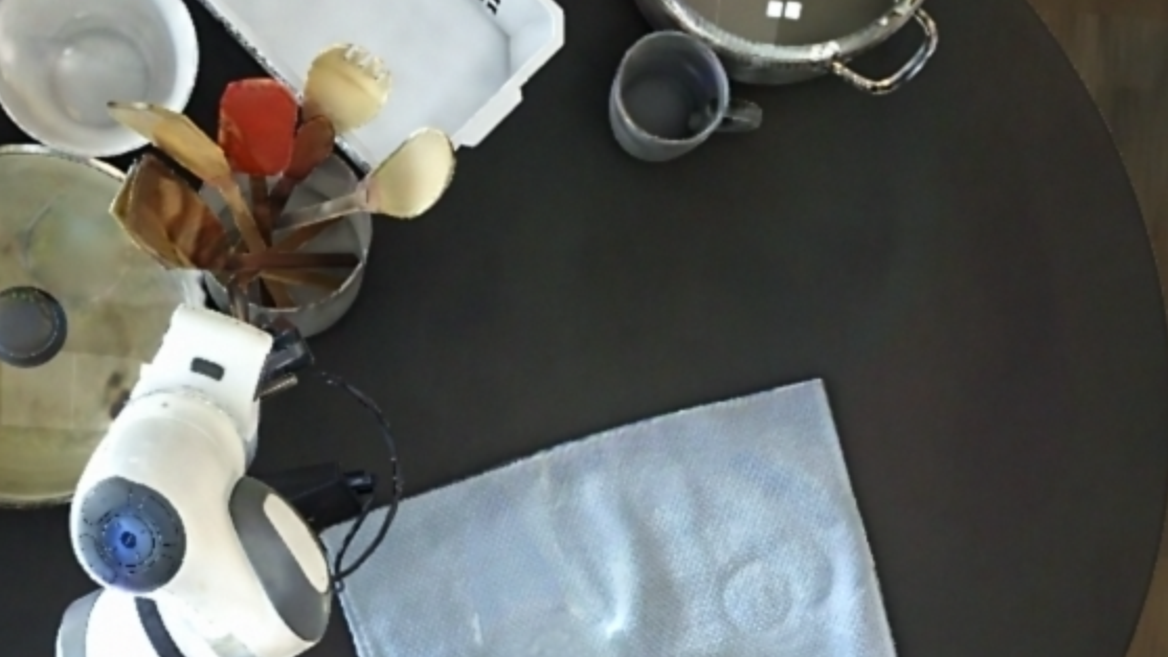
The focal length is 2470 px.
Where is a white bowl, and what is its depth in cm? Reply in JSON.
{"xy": [84, 57], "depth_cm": 194.1}
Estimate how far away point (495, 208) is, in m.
1.99
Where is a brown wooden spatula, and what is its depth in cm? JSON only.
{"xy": [204, 247], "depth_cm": 175.8}
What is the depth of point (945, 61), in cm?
204.3
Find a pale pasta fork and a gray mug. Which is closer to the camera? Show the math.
Pale pasta fork: at (354, 84), depth ≈ 175.4 cm
Gray mug: at (649, 120), depth ≈ 200.1 cm
Compare the depths: 175.4 < 200.1
Closer: pale pasta fork
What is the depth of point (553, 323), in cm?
199.2
